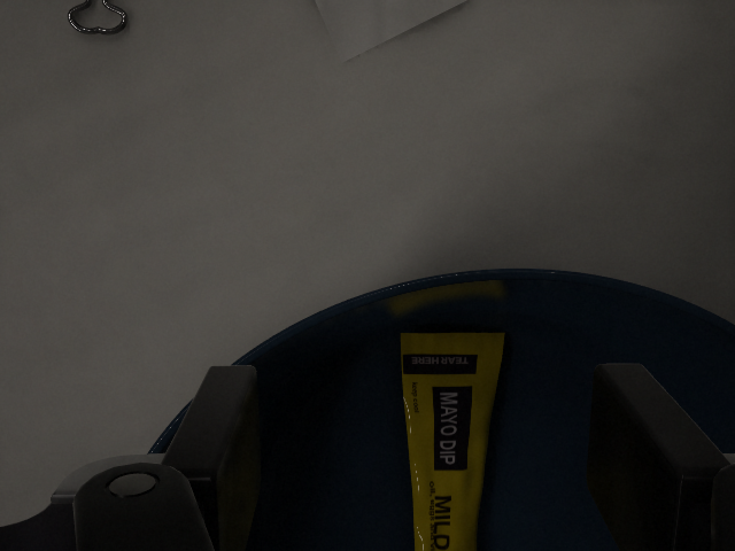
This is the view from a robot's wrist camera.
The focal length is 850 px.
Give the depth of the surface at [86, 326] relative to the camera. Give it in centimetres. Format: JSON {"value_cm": 23.7}
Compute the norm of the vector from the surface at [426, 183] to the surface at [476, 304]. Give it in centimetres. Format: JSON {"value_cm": 3.9}
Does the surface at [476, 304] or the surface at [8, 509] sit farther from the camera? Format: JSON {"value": "surface at [8, 509]"}
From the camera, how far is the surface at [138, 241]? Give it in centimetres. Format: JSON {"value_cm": 23.1}
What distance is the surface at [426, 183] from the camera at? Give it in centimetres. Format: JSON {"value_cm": 22.7}
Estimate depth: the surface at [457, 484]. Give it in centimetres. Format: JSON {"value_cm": 23.4}
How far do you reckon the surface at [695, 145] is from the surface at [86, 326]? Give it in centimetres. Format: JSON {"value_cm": 17.2}
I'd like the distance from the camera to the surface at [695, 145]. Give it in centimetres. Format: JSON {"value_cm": 22.5}
